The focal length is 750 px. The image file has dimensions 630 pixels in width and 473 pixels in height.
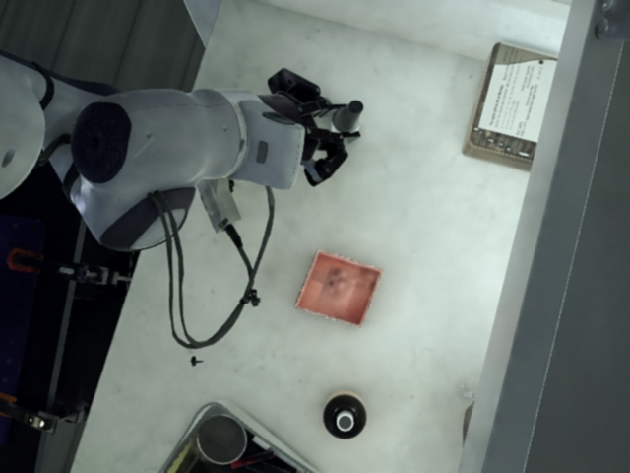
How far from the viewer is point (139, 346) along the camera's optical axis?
894 mm

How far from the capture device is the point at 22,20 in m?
1.930

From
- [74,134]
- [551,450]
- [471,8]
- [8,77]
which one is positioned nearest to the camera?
[551,450]

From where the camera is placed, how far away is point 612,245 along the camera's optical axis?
0.359 meters

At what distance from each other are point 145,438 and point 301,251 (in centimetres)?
28.6

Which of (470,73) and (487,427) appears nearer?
(487,427)

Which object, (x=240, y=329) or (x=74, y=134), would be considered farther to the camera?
(x=240, y=329)

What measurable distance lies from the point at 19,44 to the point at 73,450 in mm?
1024

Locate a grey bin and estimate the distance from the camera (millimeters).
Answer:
[245, 418], 856 millimeters

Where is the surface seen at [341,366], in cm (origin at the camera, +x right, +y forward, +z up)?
(3.1, 88.3, -15.3)

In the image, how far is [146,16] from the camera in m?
1.921

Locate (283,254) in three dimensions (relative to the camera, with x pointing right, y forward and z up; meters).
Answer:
(-0.039, 0.904, -0.022)

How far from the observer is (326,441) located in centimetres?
87.2

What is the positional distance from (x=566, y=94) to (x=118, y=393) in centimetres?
67.3

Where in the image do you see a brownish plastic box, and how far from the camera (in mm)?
[513,53], 853 mm

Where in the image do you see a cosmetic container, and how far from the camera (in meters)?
(351, 114), 0.824 meters

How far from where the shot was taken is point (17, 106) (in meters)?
0.507

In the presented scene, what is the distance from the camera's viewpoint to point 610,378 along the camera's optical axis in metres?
0.351

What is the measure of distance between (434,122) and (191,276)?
0.352 metres

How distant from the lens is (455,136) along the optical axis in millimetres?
917
